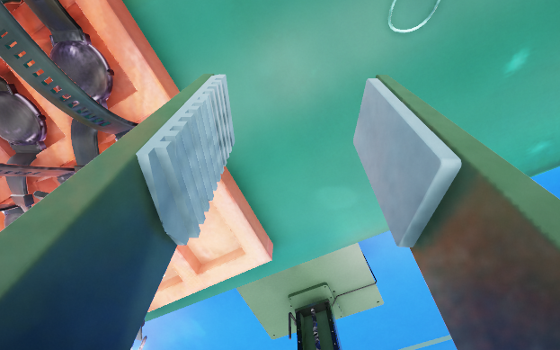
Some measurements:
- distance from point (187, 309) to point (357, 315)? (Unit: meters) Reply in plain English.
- Roughly 0.965 m.
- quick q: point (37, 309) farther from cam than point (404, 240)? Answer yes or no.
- no
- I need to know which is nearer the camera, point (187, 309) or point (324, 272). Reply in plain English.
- Going with point (324, 272).
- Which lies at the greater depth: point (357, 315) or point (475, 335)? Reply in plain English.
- The more distant is point (357, 315).
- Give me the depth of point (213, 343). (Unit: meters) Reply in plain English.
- 1.396 m from the camera.
